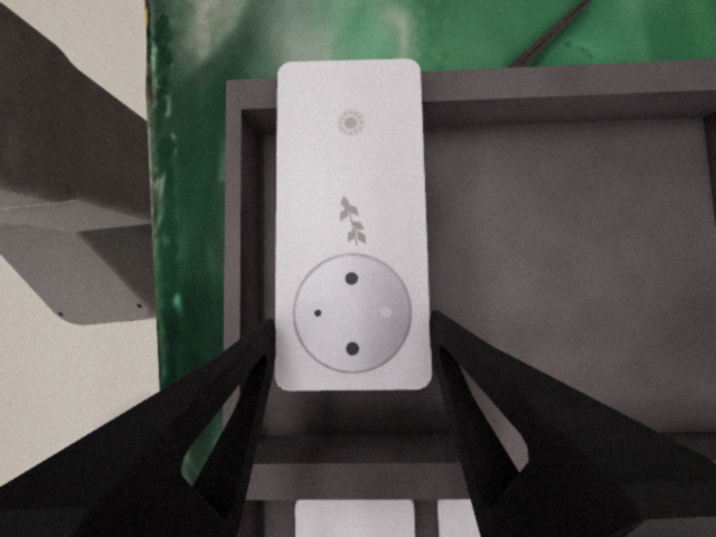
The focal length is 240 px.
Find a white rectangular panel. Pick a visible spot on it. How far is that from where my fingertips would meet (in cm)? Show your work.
Where the fingertips would meet: pixel (352, 326), depth ≈ 11.2 cm
White rectangular panel: pixel (359, 283), depth ≈ 11.2 cm
Forward = object depth - fingertip depth = 11.2 - 11.2 = 0.0 cm
Right of the fingertips ≈ 0.3 cm
Down from the fingertips ≈ -1.9 cm
Distance = √(forward² + right² + down²) = √(0.0² + 0.3² + (-1.9)²) = 1.9 cm
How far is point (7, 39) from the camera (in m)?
0.23
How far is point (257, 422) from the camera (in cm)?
9.2
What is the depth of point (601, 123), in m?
0.16
